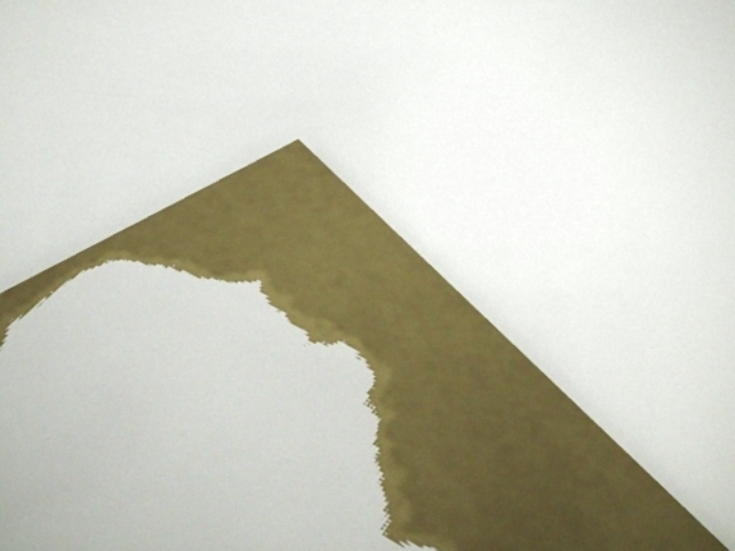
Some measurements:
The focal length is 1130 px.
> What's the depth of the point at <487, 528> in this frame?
about 19.6 centimetres
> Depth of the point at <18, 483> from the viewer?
about 20.3 centimetres
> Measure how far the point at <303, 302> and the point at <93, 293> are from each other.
about 4.4 centimetres
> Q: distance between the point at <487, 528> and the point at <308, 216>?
about 8.2 centimetres
